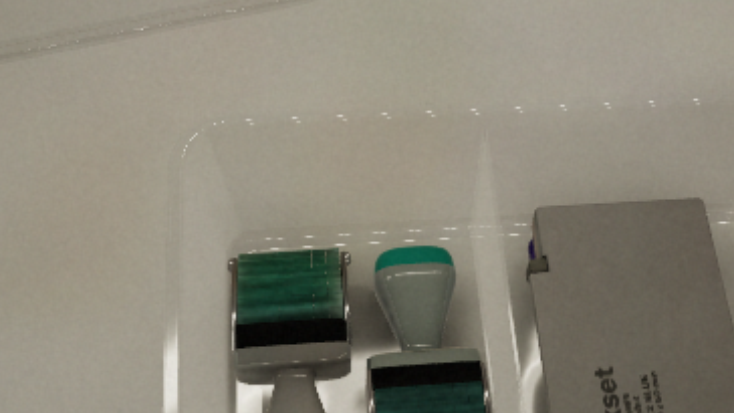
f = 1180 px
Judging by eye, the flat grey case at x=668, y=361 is 36.7 centimeters from the camera.
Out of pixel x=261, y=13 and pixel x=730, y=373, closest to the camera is pixel x=730, y=373.
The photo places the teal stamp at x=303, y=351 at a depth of 37.2 centimeters.
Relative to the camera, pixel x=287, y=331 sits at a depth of 37.2 centimeters.
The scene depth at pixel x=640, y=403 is 36.0 centimeters.
